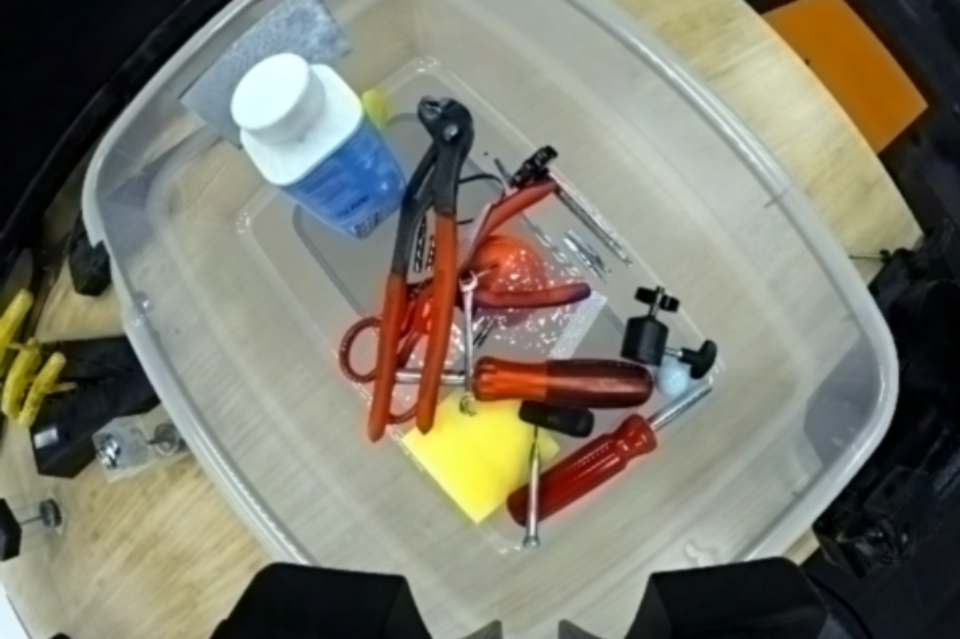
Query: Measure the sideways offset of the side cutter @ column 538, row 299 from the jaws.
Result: right: 0.2in
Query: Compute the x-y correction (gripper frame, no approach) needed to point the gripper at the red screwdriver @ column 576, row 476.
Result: right: 1.2in and down: 0.8in
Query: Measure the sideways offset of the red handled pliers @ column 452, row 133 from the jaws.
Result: left: 2.0in
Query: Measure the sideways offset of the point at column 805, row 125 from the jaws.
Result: right: 9.4in
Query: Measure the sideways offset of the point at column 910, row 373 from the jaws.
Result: right: 11.3in
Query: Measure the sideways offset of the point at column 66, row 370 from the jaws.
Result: left: 16.5in
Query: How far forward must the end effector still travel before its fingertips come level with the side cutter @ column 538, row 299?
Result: 6.6in
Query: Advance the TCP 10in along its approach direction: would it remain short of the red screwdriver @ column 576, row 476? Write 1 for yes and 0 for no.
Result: 0
